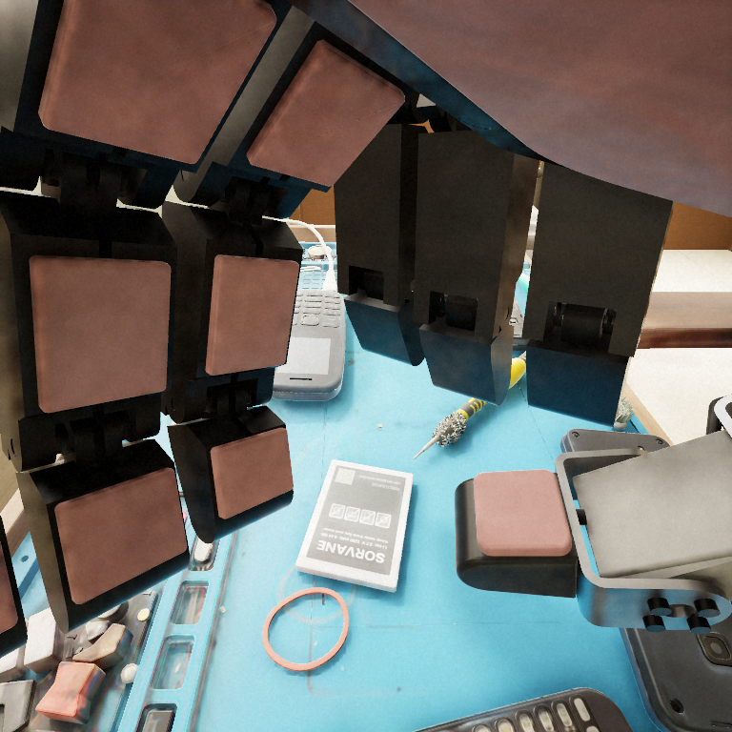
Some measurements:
the orange rubber band at (x=305, y=666) z-depth (mm) = 144
d(the orange rubber band at (x=305, y=666), point (x=537, y=377)) (mm) = 124
point (x=531, y=152) → the grey phone battery at (x=339, y=534) length (mm) = 156
camera-to-orange block at (x=63, y=706) distance (mm) = 127
camera proximity point (x=353, y=719) vs the grey phone battery at (x=339, y=534) = point (x=353, y=719)
